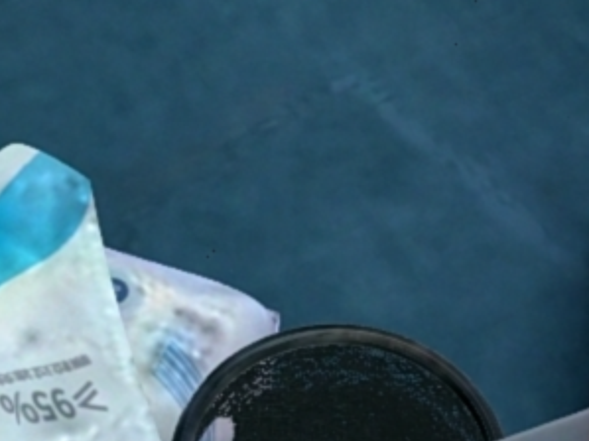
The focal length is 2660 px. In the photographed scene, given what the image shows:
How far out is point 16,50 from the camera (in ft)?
2.931

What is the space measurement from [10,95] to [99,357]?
0.191m

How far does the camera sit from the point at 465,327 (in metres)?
0.833

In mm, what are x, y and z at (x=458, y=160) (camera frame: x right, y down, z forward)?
(53, -20, 871)

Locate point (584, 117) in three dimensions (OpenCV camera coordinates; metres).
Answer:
(0.096, -0.034, 0.882)

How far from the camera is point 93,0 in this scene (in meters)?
0.907

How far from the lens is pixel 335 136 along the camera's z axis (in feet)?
2.871

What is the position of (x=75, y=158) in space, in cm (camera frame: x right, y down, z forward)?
(-7.2, -2.0, 86.8)

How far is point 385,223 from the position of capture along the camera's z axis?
855mm

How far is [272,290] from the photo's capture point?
83.9 cm

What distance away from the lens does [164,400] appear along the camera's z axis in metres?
0.722

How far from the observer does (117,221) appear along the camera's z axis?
0.853 m

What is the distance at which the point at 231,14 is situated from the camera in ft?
2.967
